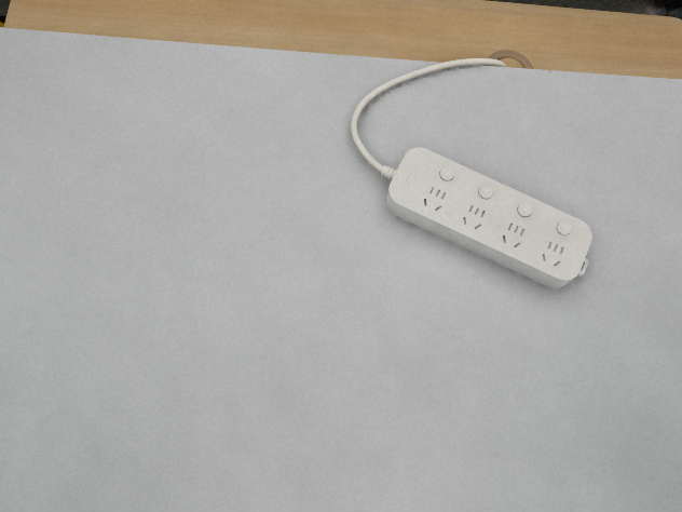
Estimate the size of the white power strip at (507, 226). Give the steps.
Actual span ≈ 22.2 cm
Edge pixels: (383, 169), (588, 264)
Span in pixels = √((588 − 383)² + (264 − 169)²) = 226 px
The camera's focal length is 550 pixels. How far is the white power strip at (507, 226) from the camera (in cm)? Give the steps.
Distance from the camera = focal length × actual span / span in pixels = 550 × 22.2 / 226 = 54.0 cm
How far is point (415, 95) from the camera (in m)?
0.607
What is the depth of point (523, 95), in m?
0.619
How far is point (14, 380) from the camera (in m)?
0.487
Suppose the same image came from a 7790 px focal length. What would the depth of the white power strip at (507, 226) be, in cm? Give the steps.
Distance from the camera = focal length × actual span / span in pixels = 7790 × 22.2 / 226 = 765.2 cm
